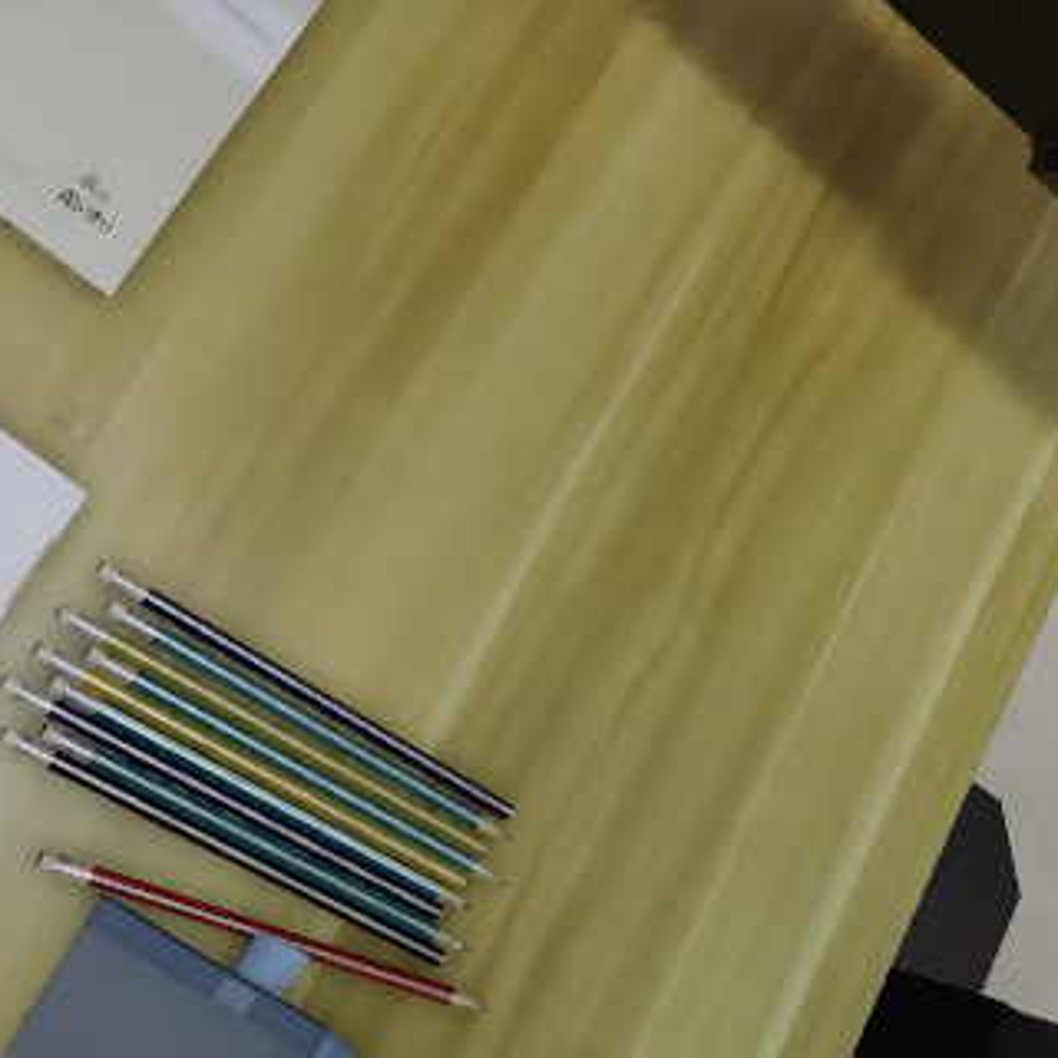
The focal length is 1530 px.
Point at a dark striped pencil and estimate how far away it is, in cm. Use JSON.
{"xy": [342, 861], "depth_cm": 57.0}
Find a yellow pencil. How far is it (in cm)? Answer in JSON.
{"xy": [170, 722], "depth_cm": 54.6}
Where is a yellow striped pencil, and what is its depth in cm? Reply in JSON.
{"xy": [81, 619], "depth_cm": 53.5}
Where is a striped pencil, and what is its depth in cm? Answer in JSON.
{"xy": [97, 762], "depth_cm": 53.5}
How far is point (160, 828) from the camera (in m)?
0.550
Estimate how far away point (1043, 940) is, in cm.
170.2
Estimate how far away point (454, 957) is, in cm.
59.5
